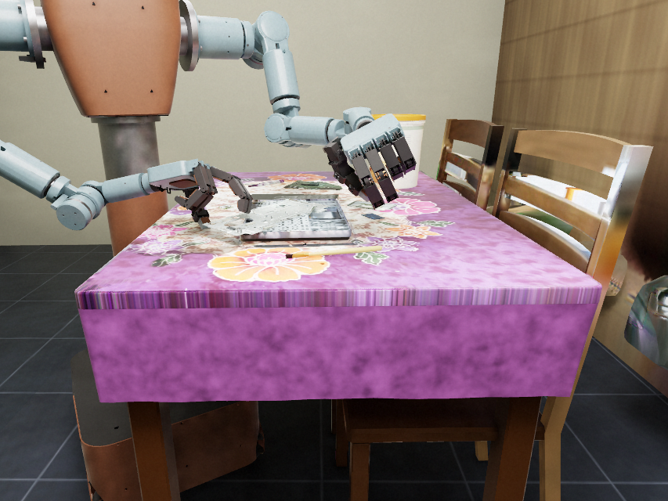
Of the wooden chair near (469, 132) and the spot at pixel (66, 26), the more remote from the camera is the wooden chair near (469, 132).
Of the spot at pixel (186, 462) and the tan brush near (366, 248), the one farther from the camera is the spot at pixel (186, 462).
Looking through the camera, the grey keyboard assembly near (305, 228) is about 92 cm away.
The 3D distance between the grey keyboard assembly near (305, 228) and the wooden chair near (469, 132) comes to 80 cm.
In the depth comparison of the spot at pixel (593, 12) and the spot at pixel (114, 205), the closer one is the spot at pixel (114, 205).
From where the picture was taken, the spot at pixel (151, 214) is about 116 cm away.
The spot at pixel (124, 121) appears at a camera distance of 107 cm.
